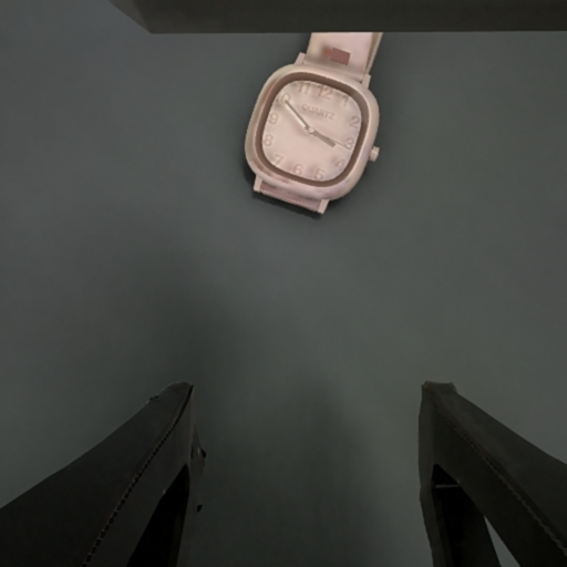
hey which is further back, pixel column 500, row 486 or pixel column 331, row 552
[A] pixel column 331, row 552
[B] pixel column 500, row 486
[A]

hey which is further back, pixel column 488, row 504 or pixel column 379, row 271
[A] pixel column 379, row 271
[B] pixel column 488, row 504
[A]

In this photo, does the pink watch at column 297, row 153 lie less than 0.3 meters from the point the shot was taken from?
[A] Yes
[B] No
[A]

How far does the camera sit from pixel column 364, row 61?
[A] 0.173 meters
[B] 0.338 meters
[A]

The pink watch at column 297, row 153 is how far from pixel column 325, row 239?
[A] 0.009 meters
[B] 0.016 meters
[C] 0.026 meters
[D] 0.006 meters
[C]

